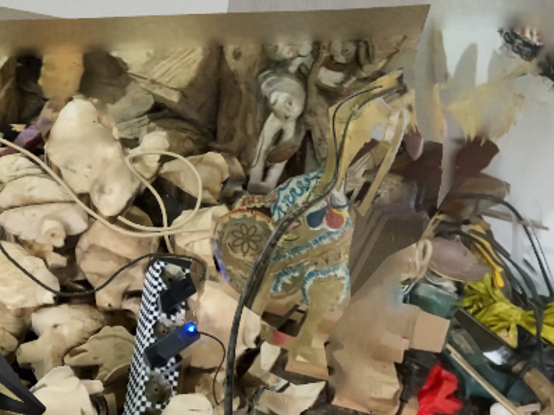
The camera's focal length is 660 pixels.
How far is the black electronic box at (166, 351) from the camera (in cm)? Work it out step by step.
Real size ~ 8.0 cm
Opposite edges: (143, 366), (199, 331)
Size in the image = sqrt((199 - 143)**2 + (366 - 331)**2) = 66 px
Distance = focal length * real size / size in the image = 660 * 8.0 / 66 = 80.0 cm
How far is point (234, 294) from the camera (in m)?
0.70
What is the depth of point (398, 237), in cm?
112.7
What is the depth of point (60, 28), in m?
1.44
